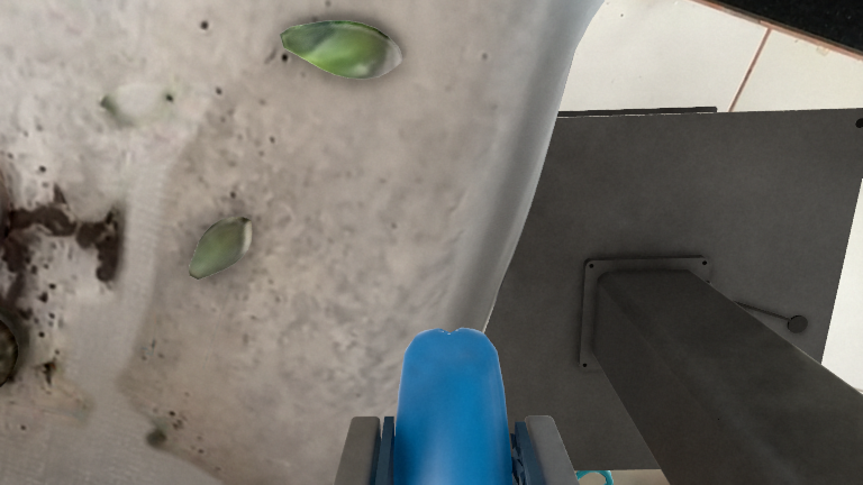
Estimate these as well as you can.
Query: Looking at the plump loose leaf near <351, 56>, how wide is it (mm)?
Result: approximately 16 millimetres
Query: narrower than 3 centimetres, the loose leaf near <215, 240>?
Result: yes
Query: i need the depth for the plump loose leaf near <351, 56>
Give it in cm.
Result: approximately 15.3 centimetres
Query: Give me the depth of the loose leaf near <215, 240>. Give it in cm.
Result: approximately 17.3 centimetres
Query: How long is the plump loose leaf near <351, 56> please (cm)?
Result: approximately 3.8 centimetres
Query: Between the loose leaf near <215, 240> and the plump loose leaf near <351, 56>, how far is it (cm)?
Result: approximately 7.7 centimetres
